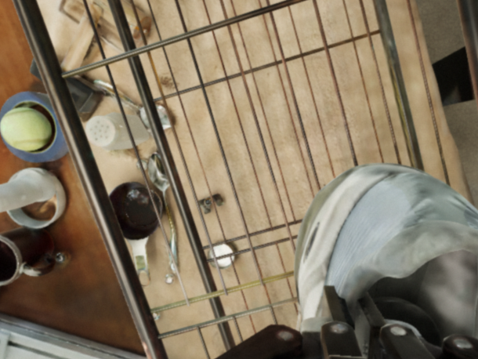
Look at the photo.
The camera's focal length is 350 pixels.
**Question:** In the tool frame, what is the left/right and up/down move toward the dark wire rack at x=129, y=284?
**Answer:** 5.6 inches to the left, then 1.2 inches down

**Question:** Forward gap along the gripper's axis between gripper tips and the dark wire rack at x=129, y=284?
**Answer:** roughly 3.8 inches

